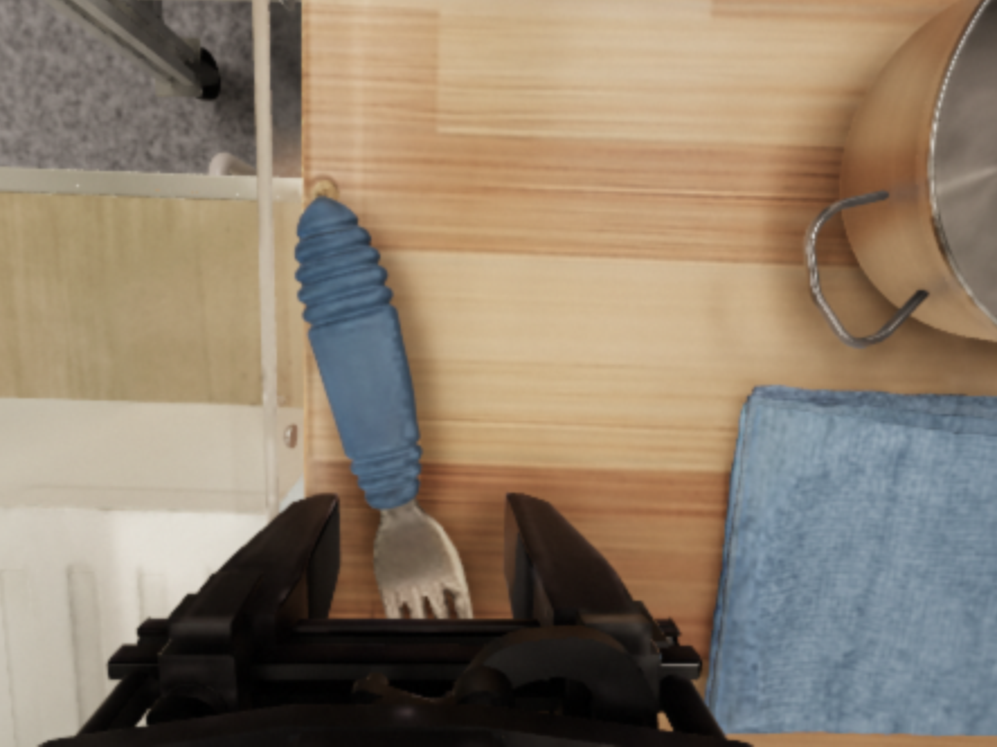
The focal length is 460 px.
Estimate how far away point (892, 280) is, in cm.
11.5
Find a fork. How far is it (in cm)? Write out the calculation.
Position in the image: (361, 415)
Opposite edges: (335, 422), (416, 401)
Span in pixels = √((416 - 335)² + (422 - 401)²) = 84 px
Actual span ≈ 2.1 cm
Depth = focal length · actual span / span in pixels = 460 · 2.1 / 84 = 11.5 cm
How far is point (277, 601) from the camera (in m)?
0.080
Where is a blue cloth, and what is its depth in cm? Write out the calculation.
Position in the image: (923, 507)
Opposite edges: (909, 733), (925, 393)
Span in pixels = √((925 - 909)² + (733 - 393)²) = 340 px
Actual span ≈ 10.3 cm
Depth = focal length · actual span / span in pixels = 460 · 10.3 / 340 = 13.9 cm
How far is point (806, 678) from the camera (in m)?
0.135
